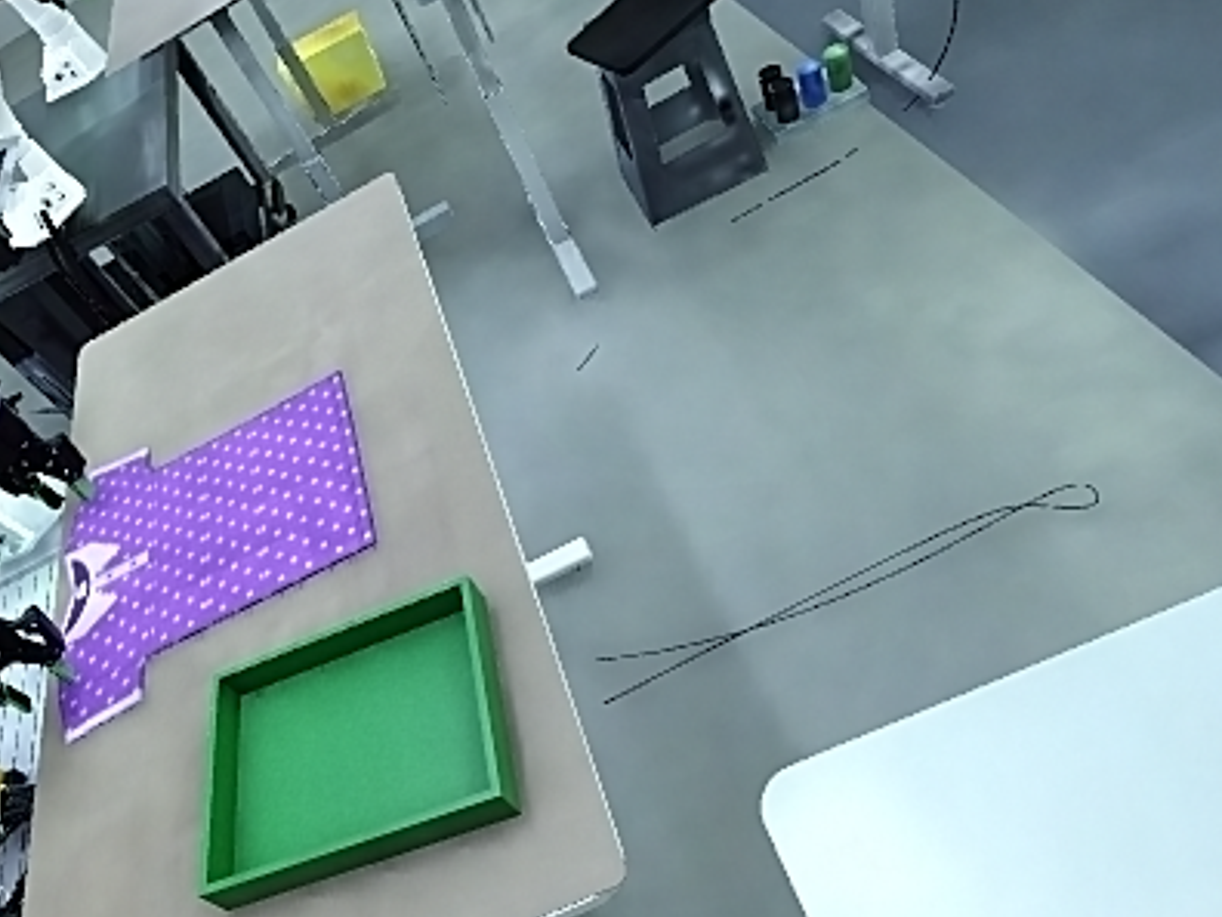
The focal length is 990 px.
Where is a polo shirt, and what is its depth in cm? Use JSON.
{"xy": [158, 551], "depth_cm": 124.0}
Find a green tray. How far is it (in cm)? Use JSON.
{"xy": [313, 764], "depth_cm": 94.2}
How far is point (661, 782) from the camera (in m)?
1.723
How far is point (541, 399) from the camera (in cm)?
242.7
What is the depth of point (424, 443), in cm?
115.3
